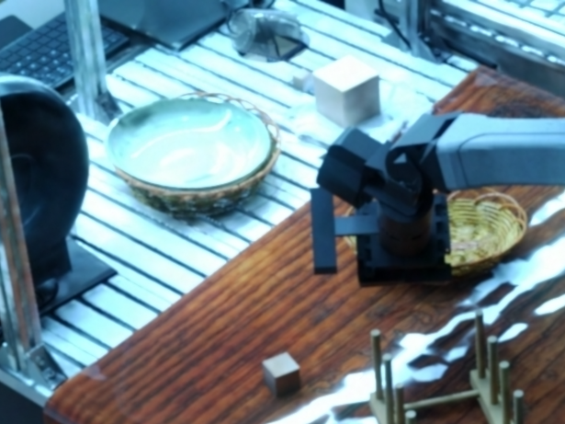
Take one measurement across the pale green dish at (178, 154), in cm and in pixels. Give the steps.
True span ≈ 20.3 cm
Edges: (103, 144), (270, 144)
Span in pixels = 270 - 103 = 167 px
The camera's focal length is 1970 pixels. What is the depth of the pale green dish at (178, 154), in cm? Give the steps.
Depth = focal length · true span / span in pixels = 1970 · 20.3 / 167 = 239.5 cm
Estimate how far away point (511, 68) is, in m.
2.55
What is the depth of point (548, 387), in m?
2.10
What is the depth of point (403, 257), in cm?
209.1
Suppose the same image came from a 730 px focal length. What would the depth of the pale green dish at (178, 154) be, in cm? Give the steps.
Depth = focal length · true span / span in pixels = 730 · 20.3 / 167 = 88.7 cm
